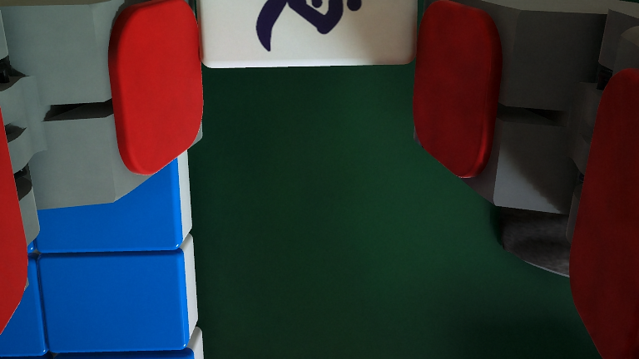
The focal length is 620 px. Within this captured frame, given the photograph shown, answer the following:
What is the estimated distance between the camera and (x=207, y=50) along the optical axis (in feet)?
0.424

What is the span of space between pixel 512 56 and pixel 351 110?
0.111 m

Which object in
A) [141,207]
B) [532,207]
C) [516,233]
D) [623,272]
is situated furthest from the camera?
[516,233]

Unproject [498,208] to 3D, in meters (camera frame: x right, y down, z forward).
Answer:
(0.062, 0.010, 0.217)

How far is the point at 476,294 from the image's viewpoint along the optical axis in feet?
0.735

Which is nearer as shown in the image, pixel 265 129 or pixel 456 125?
pixel 456 125

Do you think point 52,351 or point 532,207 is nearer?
point 532,207

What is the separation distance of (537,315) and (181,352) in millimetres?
126

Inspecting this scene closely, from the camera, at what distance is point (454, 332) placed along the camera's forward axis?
227 mm

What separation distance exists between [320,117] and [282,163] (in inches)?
0.80

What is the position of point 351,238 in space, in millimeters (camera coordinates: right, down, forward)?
(11, 21, 219)

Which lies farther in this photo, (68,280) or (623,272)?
(68,280)

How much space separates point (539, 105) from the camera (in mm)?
103

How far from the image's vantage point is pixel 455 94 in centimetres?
11.6

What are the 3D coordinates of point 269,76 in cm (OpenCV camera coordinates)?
(-1.6, -3.4, 20.7)

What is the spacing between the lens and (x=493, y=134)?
108mm

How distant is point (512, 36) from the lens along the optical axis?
0.100m

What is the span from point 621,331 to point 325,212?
0.155 m

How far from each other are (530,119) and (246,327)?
14.8 centimetres

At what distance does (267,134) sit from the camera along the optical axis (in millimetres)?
211

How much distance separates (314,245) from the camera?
0.219 metres

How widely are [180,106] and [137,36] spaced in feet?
0.070

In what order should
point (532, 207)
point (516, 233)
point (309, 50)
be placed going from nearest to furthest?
point (532, 207)
point (309, 50)
point (516, 233)
